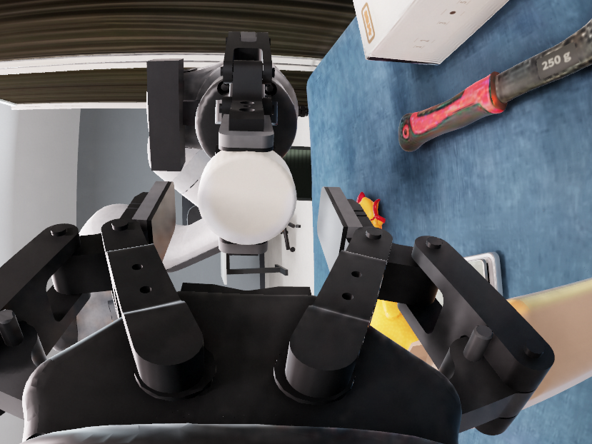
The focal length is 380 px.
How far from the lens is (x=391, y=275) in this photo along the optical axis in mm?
114

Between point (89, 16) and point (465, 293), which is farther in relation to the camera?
point (89, 16)

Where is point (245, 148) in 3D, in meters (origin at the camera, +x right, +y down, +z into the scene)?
(-0.019, -0.028, 0.145)

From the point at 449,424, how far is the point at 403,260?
60mm

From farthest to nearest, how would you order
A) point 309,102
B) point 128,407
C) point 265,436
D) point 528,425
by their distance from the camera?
1. point 309,102
2. point 528,425
3. point 128,407
4. point 265,436

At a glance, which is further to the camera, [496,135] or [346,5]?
[346,5]

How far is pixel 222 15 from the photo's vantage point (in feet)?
2.018

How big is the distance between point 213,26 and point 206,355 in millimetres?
721

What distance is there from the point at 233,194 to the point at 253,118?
0.031 meters

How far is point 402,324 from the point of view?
0.408 meters

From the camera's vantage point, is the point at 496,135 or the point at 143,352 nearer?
the point at 143,352

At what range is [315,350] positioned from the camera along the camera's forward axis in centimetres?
6.2

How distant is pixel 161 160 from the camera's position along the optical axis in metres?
0.292

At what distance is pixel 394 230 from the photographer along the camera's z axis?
47.0cm

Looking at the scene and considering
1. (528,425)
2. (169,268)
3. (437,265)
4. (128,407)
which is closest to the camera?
(128,407)

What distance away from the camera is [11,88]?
866 millimetres

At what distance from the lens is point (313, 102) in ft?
2.542

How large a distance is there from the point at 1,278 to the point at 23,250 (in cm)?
1.4

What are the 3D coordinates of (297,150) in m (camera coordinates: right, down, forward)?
(0.007, -0.283, 1.516)

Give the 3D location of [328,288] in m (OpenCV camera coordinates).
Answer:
(0.007, 0.014, 0.082)

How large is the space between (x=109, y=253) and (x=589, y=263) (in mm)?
263

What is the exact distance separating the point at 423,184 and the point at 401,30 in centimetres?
17.3

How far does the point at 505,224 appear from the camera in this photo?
280 millimetres
